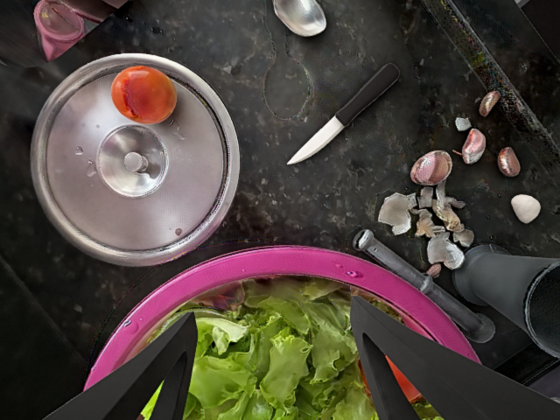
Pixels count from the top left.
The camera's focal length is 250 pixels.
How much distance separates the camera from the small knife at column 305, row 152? roughly 254mm
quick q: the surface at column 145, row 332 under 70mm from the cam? no
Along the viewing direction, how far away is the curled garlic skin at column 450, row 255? roughly 254mm
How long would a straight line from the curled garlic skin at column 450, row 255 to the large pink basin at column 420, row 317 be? roughly 114mm
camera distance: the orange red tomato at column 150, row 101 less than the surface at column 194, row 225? yes
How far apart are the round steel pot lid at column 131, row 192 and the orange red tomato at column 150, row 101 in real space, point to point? roughly 105mm
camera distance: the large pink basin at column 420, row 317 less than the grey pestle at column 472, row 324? yes
